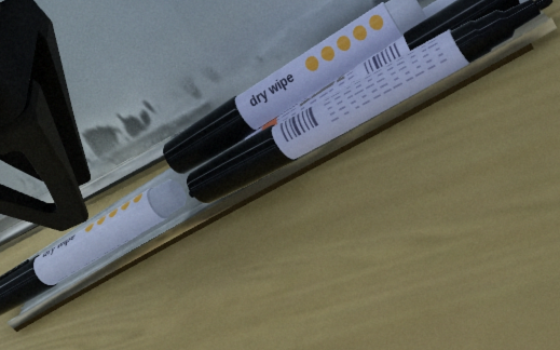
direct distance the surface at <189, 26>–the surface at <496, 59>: 17cm
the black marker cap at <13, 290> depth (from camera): 36cm
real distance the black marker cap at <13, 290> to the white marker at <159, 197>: 10cm
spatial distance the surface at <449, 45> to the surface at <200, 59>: 16cm
